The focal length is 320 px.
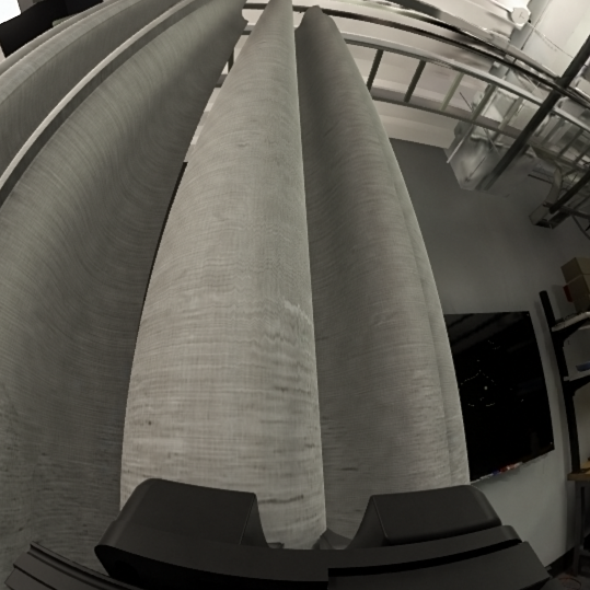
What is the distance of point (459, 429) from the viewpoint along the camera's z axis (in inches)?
8.85

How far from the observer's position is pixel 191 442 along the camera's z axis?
0.088 metres

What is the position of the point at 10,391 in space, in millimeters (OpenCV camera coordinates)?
(-141, 46, 108)

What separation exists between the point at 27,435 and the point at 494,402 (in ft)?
5.909

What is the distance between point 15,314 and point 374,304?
245 millimetres

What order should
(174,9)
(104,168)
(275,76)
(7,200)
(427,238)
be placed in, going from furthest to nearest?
(427,238) → (174,9) → (275,76) → (104,168) → (7,200)

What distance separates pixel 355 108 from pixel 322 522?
0.425 meters

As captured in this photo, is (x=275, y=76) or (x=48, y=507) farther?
(x=275, y=76)

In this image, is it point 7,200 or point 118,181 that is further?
point 118,181

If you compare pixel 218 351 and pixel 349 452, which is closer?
pixel 218 351

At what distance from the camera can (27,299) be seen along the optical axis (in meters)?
0.127

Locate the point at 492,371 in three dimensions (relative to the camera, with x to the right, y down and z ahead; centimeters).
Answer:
(105.6, 41.1, 145.3)

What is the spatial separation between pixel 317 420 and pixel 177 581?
95 millimetres

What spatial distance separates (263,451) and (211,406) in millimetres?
21

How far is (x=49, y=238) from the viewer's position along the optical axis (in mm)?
144

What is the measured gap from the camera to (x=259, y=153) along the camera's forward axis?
0.158 m

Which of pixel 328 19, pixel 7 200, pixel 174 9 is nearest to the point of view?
pixel 7 200

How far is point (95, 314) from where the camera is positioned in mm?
199

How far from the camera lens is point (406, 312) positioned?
0.785ft

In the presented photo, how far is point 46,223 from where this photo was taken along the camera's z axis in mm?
140

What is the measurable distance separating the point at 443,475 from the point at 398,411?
0.203 ft

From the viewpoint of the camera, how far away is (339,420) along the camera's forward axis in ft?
0.809

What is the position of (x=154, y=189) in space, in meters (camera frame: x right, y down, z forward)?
(-0.136, -0.101, 0.277)
